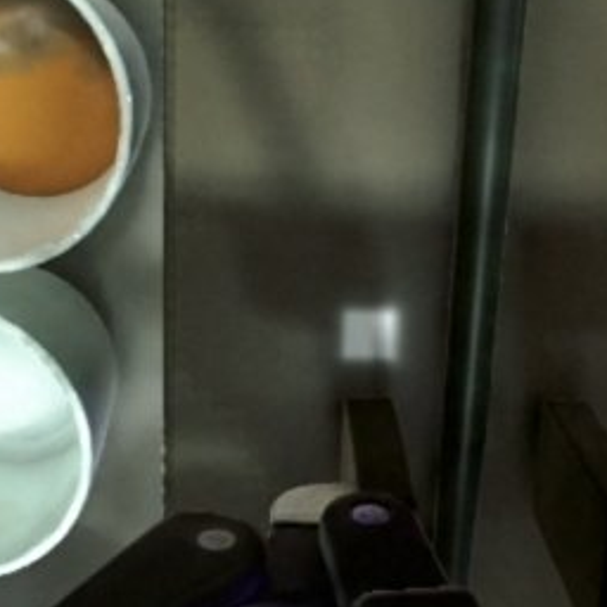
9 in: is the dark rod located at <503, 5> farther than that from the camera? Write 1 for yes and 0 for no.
0

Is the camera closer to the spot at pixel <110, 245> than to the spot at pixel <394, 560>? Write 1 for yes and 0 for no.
0

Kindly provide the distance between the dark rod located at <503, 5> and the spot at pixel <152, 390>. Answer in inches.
Around 9.7 in.

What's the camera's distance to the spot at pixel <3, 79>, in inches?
Around 12.5 in.

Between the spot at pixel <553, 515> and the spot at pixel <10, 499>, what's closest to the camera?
The spot at pixel <553, 515>.

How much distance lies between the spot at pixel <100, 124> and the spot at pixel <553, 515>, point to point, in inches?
Around 8.4 in.

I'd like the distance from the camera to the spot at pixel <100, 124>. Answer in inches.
Around 12.6 in.

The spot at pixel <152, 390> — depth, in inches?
Around 14.2 in.

